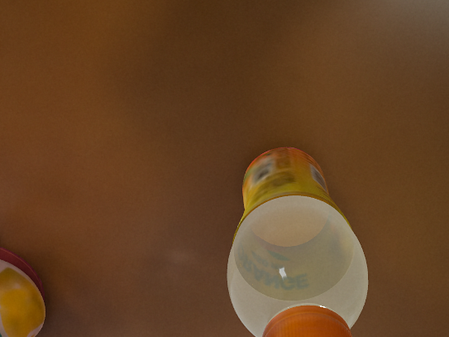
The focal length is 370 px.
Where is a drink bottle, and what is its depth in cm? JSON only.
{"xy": [280, 257], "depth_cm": 14.4}
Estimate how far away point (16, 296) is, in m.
0.313
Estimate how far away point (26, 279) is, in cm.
32.8
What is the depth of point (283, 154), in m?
0.261
